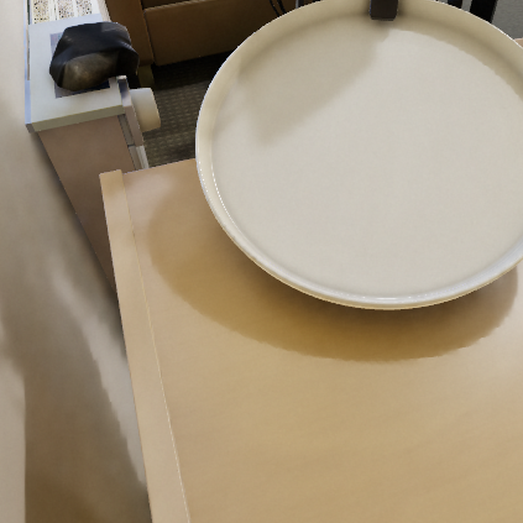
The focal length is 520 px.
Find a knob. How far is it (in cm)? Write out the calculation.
Location: (147, 103)
Endpoints: (140, 89), (151, 129)
Size in pixels = sqrt((151 - 140)^2 + (129 - 89)^2) = 41 px
Actual size: about 6.0 cm
Distance from the camera = focal length * actual size / size in pixels = 520 * 6.0 / 41 = 76.1 cm
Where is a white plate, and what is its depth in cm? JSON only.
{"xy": [322, 121], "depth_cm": 39.1}
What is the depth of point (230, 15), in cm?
175.8
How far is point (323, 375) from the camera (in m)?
0.319
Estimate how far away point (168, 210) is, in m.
0.414
